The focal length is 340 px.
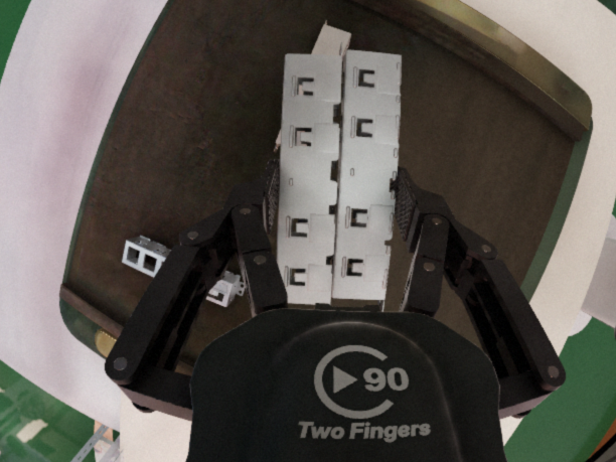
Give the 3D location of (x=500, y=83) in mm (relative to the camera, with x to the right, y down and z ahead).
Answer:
(203, -153, 289)

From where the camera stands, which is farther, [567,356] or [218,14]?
[567,356]

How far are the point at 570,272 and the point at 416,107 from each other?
0.310 meters

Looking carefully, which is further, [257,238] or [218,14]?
[218,14]

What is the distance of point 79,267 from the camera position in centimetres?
35.3

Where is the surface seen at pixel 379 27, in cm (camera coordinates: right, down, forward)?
(7.4, -20.6, 29.4)

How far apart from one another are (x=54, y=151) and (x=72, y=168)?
0.056m

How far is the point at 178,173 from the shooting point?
12.91 inches

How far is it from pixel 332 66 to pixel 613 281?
86.2cm

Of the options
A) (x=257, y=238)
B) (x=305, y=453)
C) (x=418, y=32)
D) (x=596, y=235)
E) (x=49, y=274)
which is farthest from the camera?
(x=49, y=274)

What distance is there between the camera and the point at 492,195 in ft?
0.999

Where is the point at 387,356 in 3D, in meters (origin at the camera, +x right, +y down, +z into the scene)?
(0.016, 0.025, 0.064)

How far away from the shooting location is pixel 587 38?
306 millimetres

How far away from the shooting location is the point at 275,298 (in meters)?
0.091

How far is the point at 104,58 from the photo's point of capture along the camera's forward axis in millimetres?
424

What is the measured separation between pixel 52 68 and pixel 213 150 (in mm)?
423

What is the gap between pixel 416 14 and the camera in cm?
27.8

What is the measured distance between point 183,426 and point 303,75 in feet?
1.612

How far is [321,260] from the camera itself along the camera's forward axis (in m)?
0.163

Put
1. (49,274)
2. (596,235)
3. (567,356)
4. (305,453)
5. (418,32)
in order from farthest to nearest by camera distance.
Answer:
(567,356), (49,274), (596,235), (418,32), (305,453)

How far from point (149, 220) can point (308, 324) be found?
0.309 m

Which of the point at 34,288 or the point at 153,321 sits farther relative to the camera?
the point at 34,288

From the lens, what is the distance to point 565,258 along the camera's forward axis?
35.4 centimetres
